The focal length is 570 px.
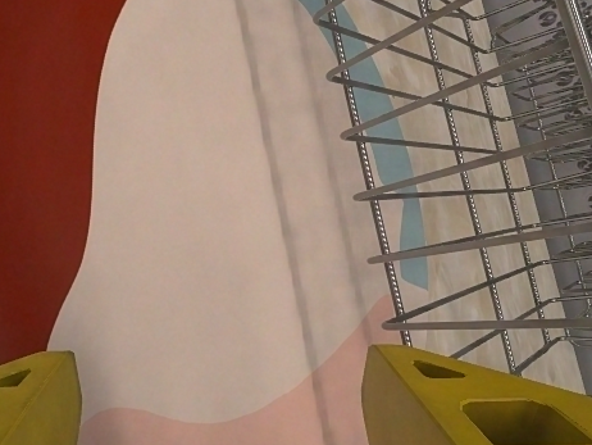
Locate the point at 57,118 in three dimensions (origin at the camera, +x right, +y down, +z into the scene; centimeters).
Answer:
(-6.6, -2.8, 14.9)

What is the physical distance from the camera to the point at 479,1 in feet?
1.831

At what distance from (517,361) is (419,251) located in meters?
0.252

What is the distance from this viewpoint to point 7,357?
0.122 metres

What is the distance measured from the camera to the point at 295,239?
227 mm

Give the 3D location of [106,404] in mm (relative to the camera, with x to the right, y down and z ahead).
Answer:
(-49, 47, 145)

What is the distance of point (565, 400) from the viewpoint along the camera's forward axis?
0.247 feet

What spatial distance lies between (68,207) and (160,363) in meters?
0.052

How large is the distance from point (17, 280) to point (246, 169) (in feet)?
0.327

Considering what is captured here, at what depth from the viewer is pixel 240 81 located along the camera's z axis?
0.219 metres

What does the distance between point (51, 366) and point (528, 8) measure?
61.1cm

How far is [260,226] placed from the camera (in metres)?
0.211

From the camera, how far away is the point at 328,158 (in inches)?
10.26

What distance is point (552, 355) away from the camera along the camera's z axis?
1.602 feet

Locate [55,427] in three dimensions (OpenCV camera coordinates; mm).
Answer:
(-34, 29, 79)

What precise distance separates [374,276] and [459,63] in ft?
0.855

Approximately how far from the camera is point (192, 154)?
0.619ft
